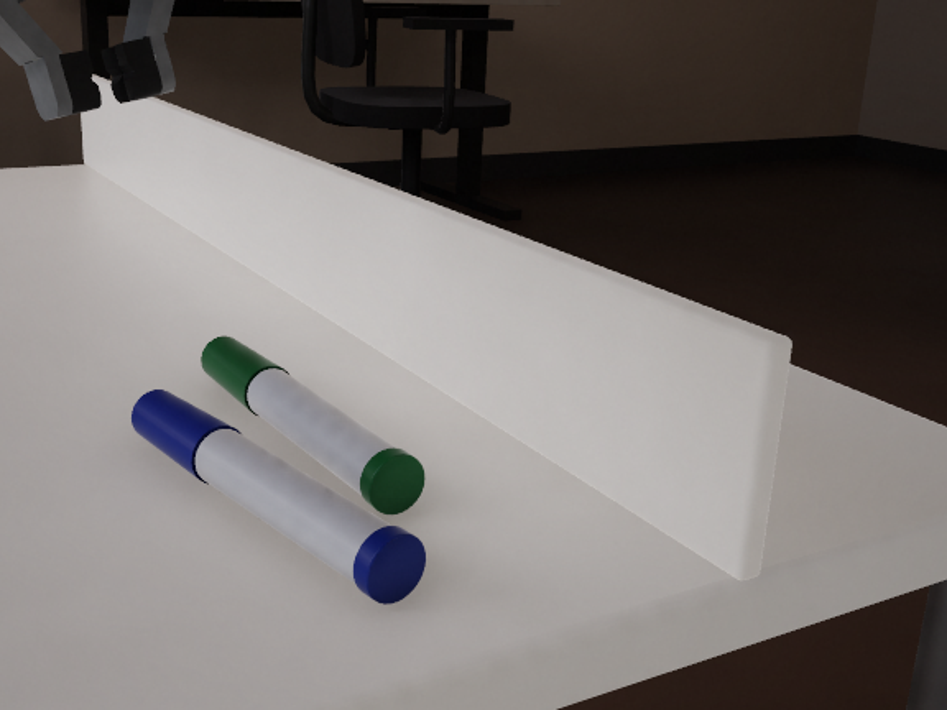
required jaw opening for the green-capped marker located at (x=268, y=398) - 1.7 centimeters.
the blue-capped marker located at (x=375, y=561) est. width - 1.7 centimeters.
the blue-capped marker located at (x=375, y=561) vs the green-capped marker located at (x=268, y=398) farther - The green-capped marker.
